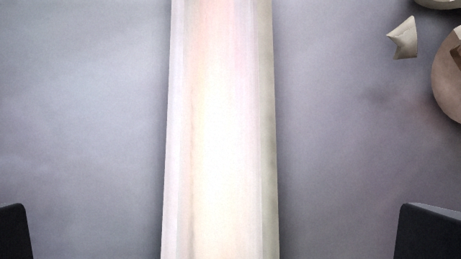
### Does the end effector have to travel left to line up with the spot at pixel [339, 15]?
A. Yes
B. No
B. No

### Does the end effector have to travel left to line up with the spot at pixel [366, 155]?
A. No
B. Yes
A. No

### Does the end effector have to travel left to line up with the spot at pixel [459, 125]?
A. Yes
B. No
B. No

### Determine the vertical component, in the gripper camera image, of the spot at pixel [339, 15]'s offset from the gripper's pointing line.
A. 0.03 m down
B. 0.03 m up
B. 0.03 m up

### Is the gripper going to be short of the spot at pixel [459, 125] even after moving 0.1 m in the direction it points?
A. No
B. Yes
A. No

